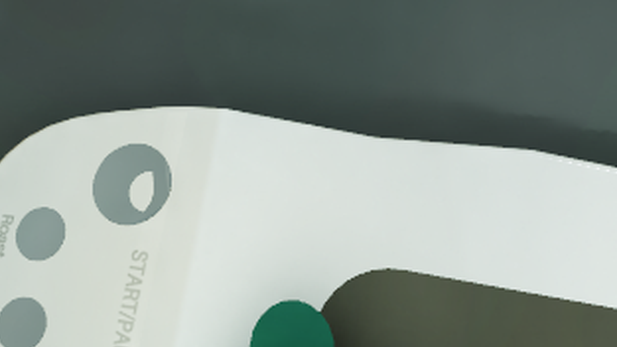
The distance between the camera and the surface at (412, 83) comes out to 0.27 metres.
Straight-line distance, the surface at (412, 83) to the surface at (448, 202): 0.04 metres.
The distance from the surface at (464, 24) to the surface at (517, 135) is 0.02 metres.
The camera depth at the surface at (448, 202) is 0.23 metres.
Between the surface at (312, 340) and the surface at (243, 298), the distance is 0.02 metres.
